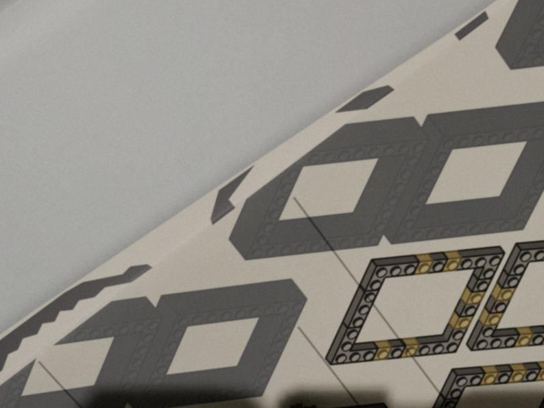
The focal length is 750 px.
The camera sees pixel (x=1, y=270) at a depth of 20.8 centimeters.
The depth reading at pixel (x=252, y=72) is 19.5 centimeters.
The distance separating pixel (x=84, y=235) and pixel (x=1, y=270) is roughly 2.5 centimeters.
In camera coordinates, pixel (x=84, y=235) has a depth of 20.5 centimeters.
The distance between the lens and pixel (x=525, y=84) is 18.9 centimeters.
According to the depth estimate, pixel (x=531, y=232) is 19.5 centimeters from the camera.
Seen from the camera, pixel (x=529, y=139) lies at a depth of 19.1 centimeters.
